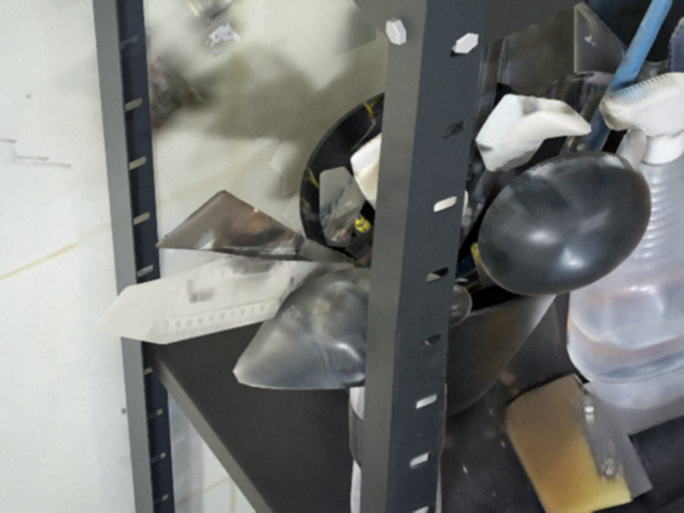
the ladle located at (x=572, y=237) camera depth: 1.31 m
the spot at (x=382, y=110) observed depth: 1.49 m
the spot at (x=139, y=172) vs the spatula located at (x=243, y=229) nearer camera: the spatula located at (x=243, y=229)
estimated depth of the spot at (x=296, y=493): 1.51 m
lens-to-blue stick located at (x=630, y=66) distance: 1.41 m
